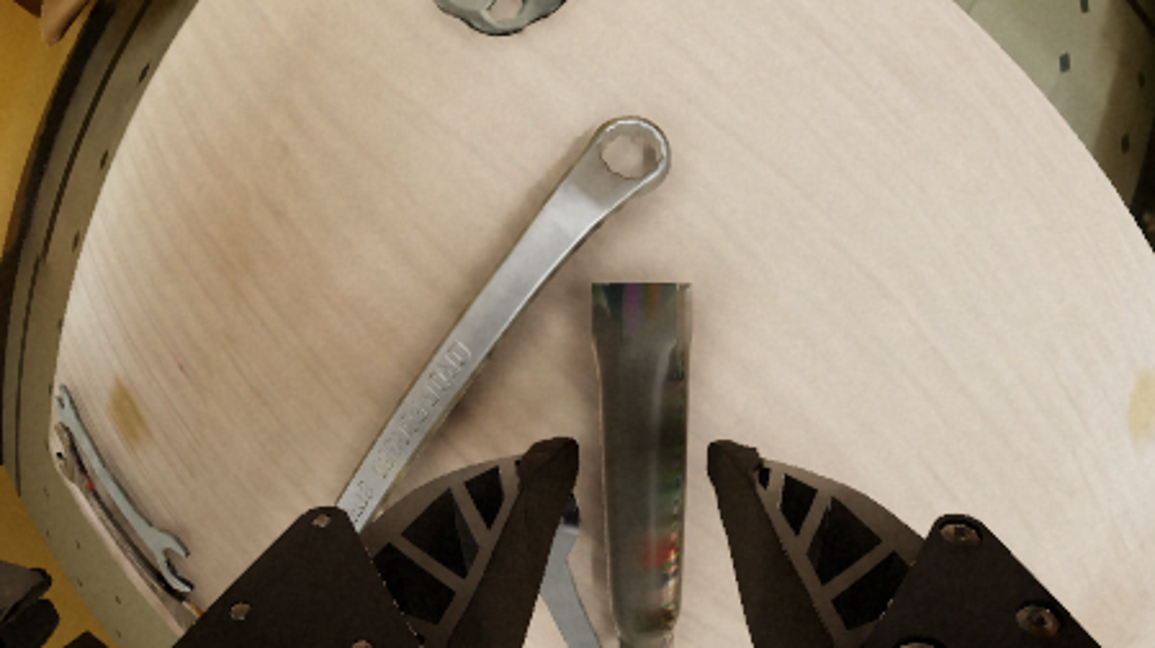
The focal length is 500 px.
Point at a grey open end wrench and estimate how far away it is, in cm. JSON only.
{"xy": [564, 605], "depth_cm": 13.7}
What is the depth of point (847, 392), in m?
0.140
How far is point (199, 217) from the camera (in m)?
0.131
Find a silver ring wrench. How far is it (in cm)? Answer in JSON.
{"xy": [582, 201], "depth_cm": 11.8}
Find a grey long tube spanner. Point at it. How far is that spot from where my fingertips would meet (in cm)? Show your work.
Where the fingertips would meet: at (633, 473), depth ≈ 11.6 cm
Grey long tube spanner: at (649, 608), depth ≈ 12.0 cm
Forward = object depth - fingertip depth = 12.0 - 11.6 = 0.4 cm
Right of the fingertips ≈ 0.4 cm
Down from the fingertips ≈ 4.2 cm
Distance = √(forward² + right² + down²) = √(0.4² + 0.4² + 4.2²) = 4.2 cm
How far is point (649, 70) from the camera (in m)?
0.134
